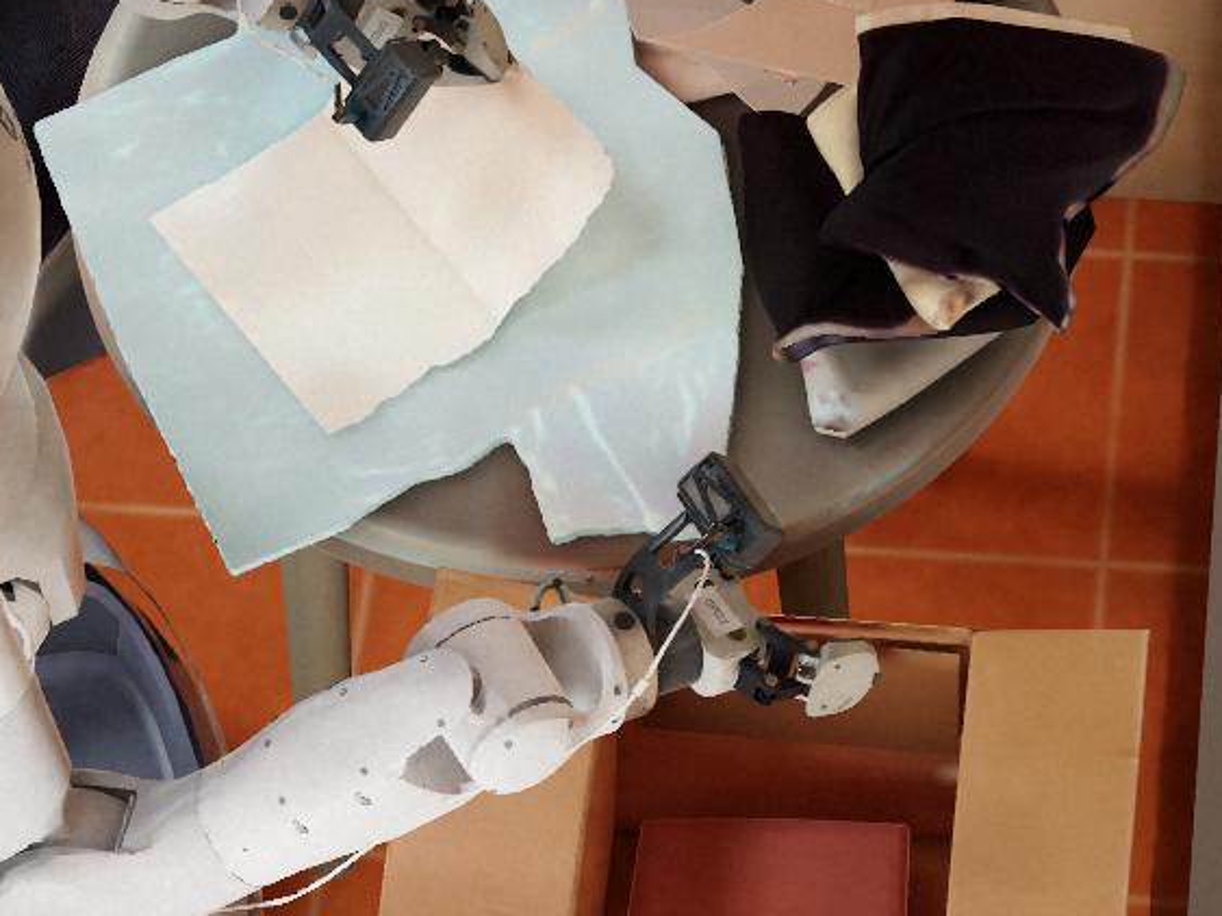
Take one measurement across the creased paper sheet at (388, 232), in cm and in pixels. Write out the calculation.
Physical span ~ 27.2 cm
Edge pixels: (241, 330), (572, 110)
Span in pixels = sqrt((572 - 241)**2 + (330 - 110)**2) = 397 px
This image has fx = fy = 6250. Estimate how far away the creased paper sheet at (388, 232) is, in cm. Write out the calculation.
Depth = focal length * physical span / span in pixels = 6250 * 27.2 / 397 = 428.2 cm
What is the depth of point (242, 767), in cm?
379.8
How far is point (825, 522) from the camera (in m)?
4.181
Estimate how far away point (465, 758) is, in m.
3.735
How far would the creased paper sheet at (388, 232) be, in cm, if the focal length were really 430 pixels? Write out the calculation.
Depth = focal length * physical span / span in pixels = 430 * 27.2 / 397 = 29.5 cm
